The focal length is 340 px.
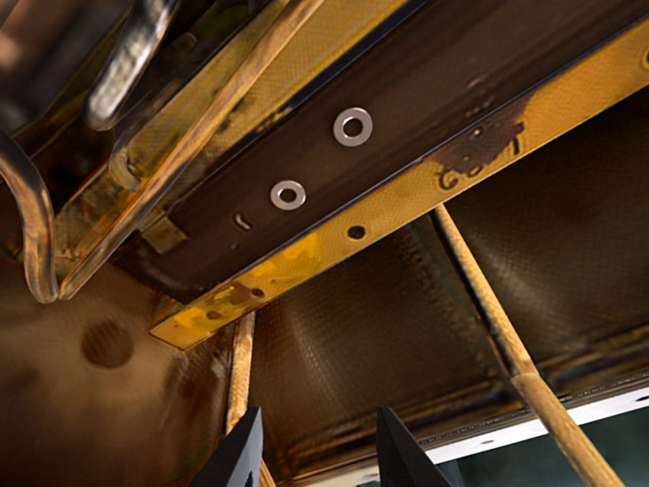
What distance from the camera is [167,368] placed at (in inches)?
12.94

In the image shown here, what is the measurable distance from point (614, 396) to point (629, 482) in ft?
3.196

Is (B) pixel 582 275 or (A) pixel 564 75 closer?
(A) pixel 564 75

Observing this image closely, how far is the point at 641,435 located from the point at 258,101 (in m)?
1.183

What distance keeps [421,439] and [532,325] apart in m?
0.107

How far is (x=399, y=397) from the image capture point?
252 mm

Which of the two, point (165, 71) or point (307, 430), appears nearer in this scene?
point (165, 71)

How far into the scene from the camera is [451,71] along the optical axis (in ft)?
0.609

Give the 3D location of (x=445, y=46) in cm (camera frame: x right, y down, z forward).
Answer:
(6.3, -10.3, 17.7)

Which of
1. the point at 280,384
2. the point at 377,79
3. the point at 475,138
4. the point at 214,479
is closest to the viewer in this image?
the point at 214,479

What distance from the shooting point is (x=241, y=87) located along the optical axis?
0.163 metres

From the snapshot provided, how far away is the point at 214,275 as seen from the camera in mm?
276

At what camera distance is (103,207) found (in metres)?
0.234

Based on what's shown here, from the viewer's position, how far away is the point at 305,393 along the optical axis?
30.5 centimetres

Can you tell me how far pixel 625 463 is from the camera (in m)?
0.835

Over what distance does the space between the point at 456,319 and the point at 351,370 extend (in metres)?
0.098

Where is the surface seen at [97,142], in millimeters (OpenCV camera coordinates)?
(-273, -121, 398)
